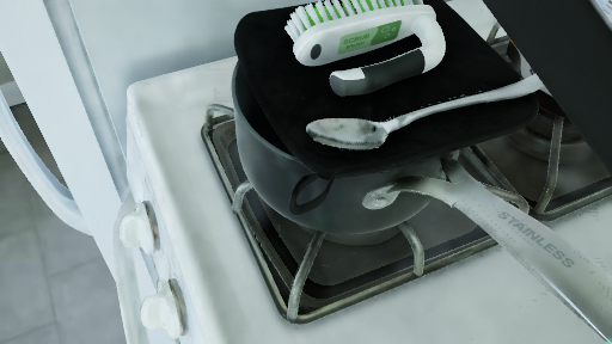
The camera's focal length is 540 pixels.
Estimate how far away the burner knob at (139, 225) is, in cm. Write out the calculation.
Real span ≈ 4.6 cm
Edge pixels: (139, 199), (139, 247)
Span in pixels = 247 − 199 = 48 px
Distance from the camera = focal length × real span / span in pixels = 540 × 4.6 / 48 = 51.8 cm
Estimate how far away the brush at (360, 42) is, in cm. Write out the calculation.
Real span ≈ 10.2 cm
Edge pixels: (296, 59), (437, 23)
Span in pixels = √((437 − 296)² + (59 − 23)²) = 146 px
Distance from the camera = focal length × real span / span in pixels = 540 × 10.2 / 146 = 37.7 cm
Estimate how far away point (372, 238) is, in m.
0.460
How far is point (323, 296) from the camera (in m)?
0.417
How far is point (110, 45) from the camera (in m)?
0.530
